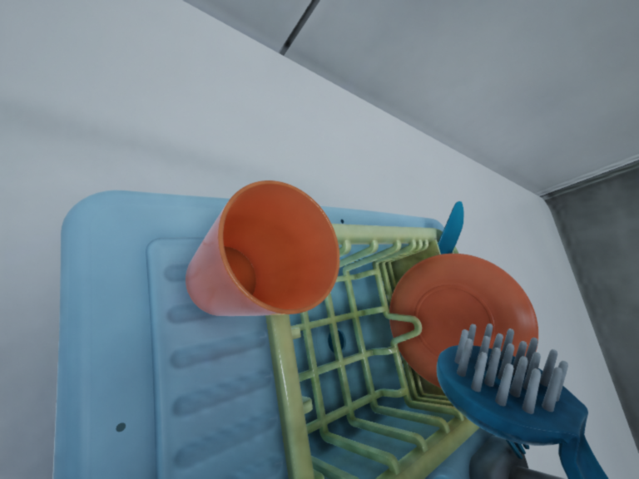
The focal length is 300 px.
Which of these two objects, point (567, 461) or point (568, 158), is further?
point (568, 158)

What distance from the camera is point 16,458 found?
0.146 meters

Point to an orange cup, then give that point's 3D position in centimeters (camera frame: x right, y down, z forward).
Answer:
(239, 263), at (-3.5, 1.0, 13.2)

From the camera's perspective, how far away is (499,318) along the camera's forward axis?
0.635ft

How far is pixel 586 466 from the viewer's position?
0.288 ft

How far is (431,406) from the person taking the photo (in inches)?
8.18

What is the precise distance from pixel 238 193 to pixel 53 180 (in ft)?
0.595

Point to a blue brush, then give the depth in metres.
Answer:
(536, 407), 0.089 metres

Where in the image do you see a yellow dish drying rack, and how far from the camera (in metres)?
(294,446), 0.119 metres

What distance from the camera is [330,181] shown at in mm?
346

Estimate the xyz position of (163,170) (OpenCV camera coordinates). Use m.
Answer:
(-0.121, -0.053, 0.233)

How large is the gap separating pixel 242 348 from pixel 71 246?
0.072 meters

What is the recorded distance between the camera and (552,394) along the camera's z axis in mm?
87

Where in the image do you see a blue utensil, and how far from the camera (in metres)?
(453, 236), 0.236 metres

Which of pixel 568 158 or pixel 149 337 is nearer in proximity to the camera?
pixel 149 337

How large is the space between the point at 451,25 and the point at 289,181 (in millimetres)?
269

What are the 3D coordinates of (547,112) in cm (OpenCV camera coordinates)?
(39.2, -21.9, 51.6)

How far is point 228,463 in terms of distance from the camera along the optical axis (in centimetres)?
10.9

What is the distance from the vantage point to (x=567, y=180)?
78.9 cm

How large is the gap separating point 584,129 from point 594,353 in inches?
21.10

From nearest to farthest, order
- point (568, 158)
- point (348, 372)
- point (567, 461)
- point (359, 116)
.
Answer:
point (567, 461) < point (348, 372) < point (359, 116) < point (568, 158)
